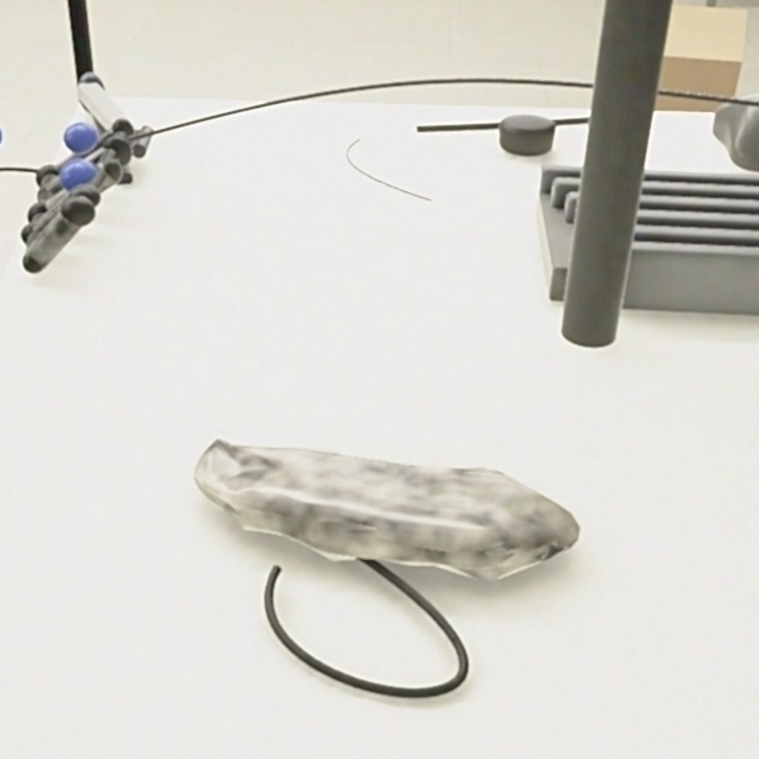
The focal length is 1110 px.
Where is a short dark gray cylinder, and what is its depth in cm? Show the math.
Location: (521, 125)
Edge pixels: (498, 134), (556, 134)
Apparent size = 556 − 498 = 58 px
Physical size ≈ 3.9 cm
Depth = focal length × physical size / apparent size = 1110 × 3.9 / 58 = 74.6 cm
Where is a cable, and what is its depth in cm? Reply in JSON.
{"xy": [334, 675], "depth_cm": 35.5}
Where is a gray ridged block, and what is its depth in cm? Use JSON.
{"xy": [706, 239], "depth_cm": 57.0}
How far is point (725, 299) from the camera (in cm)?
56.5
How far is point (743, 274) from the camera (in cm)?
55.7
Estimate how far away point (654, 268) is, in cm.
55.7
